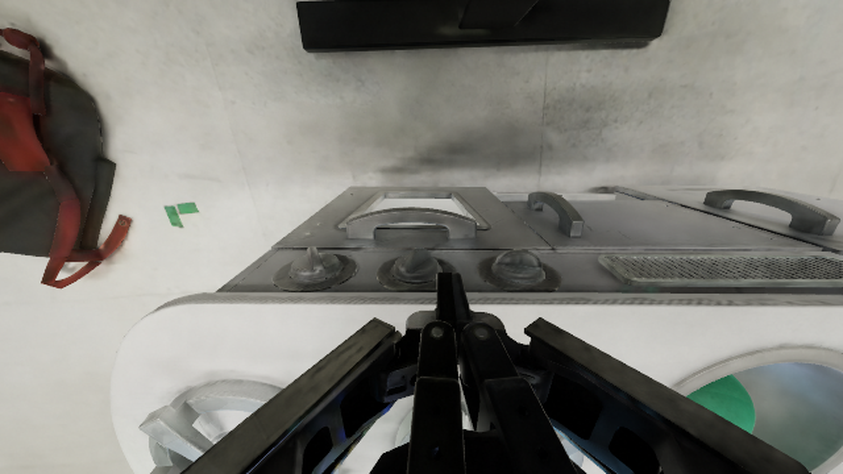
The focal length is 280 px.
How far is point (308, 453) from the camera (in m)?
0.078
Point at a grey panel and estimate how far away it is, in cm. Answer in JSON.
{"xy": [790, 207], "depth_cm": 29.5}
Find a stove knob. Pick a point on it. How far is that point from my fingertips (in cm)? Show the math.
Where the fingertips would meet: at (448, 288), depth ≈ 14.0 cm
Stove knob: at (310, 266), depth ≈ 19.8 cm
Forward = object depth − fingertip depth = 19.8 − 14.0 = 5.8 cm
Right of the fingertips ≈ -9.3 cm
Down from the fingertips ≈ -0.4 cm
Straight-line distance = √(forward² + right² + down²) = √(5.8² + (-9.3)² + (-0.4)²) = 11.0 cm
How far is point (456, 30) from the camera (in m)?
0.460
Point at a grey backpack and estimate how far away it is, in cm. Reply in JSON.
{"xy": [59, 152], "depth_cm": 50.4}
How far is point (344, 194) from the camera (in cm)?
45.7
